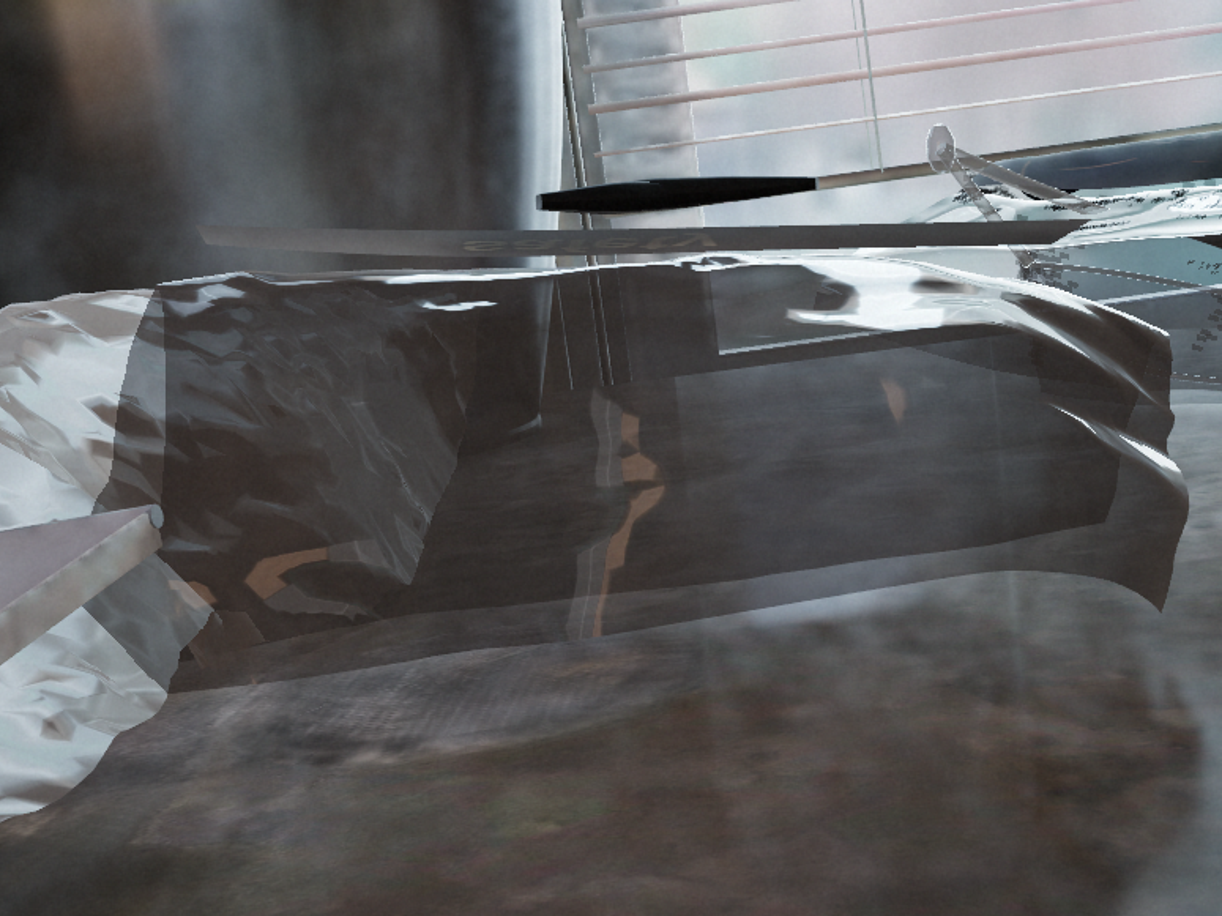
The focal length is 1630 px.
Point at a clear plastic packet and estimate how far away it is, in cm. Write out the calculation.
Pixel: (722, 380)
Edge pixels: (112, 465), (1169, 379)
Apparent size = sqrt((1169 - 112)**2 + (465 - 379)**2) = 1060 px
True size ~ 12.7 cm
Distance = focal length * true size / apparent size = 1630 * 12.7 / 1060 = 19.5 cm
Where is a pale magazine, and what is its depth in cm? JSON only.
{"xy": [0, 595], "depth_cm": 13.5}
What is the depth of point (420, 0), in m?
0.415
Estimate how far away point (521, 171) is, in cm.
45.3
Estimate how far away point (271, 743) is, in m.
0.196
